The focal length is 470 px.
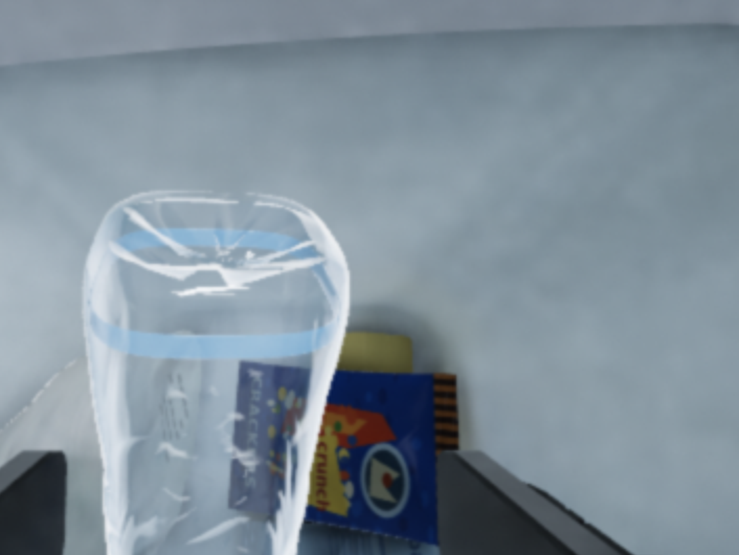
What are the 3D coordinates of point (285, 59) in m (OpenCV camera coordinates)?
(-0.014, -0.036, 0.075)

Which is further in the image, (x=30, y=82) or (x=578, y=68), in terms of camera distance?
(x=578, y=68)

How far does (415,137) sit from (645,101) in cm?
3.9

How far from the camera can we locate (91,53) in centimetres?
5.5

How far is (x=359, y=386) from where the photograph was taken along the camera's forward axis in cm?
23.5

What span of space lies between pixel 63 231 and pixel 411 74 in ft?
0.345

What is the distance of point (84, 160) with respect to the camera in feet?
0.304

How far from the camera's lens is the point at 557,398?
0.547 ft

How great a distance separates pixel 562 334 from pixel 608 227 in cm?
4.3

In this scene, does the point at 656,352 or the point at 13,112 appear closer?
the point at 13,112

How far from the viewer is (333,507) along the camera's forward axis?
0.223 metres

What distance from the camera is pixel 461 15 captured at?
0.205 feet

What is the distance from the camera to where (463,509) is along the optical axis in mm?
89

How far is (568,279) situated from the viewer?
153 millimetres

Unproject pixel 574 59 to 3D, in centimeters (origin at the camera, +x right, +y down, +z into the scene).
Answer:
(3.2, -3.7, 8.8)

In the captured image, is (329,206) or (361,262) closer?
(329,206)

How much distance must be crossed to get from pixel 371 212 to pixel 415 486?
13.8 centimetres

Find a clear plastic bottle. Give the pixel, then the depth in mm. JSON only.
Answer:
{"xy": [199, 325], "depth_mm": 78}
